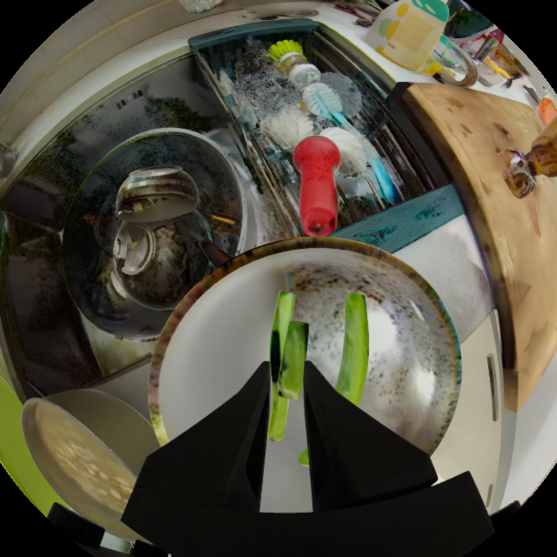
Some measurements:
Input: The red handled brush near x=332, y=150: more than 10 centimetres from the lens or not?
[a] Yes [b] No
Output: [a] Yes
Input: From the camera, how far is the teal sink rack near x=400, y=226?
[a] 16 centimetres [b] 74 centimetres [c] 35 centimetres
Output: [a] 16 centimetres
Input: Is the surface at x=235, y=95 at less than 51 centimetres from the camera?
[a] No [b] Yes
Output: [b] Yes
